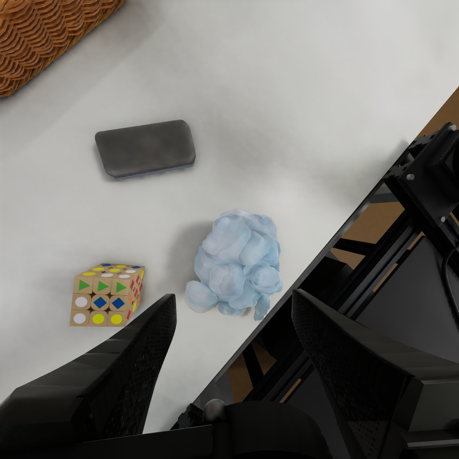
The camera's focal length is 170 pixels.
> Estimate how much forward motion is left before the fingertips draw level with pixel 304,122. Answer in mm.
206 millimetres.
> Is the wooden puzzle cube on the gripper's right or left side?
Left.
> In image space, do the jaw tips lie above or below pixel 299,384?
Above.
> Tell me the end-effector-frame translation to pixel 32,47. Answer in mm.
207 millimetres left / 222 millimetres up / 137 millimetres forward.
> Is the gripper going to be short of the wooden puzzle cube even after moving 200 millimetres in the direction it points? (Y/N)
N.
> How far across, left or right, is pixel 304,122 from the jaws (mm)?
129 millimetres right.
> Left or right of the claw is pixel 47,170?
Left.
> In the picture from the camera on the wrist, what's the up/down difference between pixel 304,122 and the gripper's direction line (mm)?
179 millimetres up.
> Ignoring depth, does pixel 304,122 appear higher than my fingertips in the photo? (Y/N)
Y.
